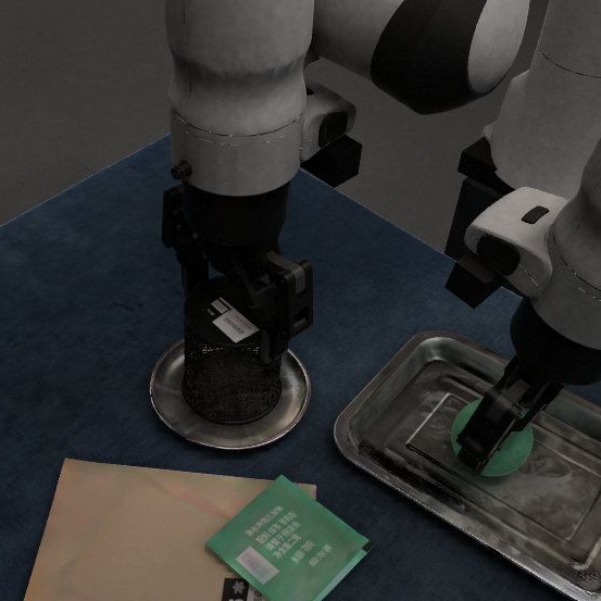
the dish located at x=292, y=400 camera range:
75.5 centimetres.
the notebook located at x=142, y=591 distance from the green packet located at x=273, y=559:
9.6 centimetres.
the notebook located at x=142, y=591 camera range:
60.3 centimetres.
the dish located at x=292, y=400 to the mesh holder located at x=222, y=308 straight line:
11.4 centimetres.
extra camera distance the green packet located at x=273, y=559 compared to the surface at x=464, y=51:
12.5 centimetres.
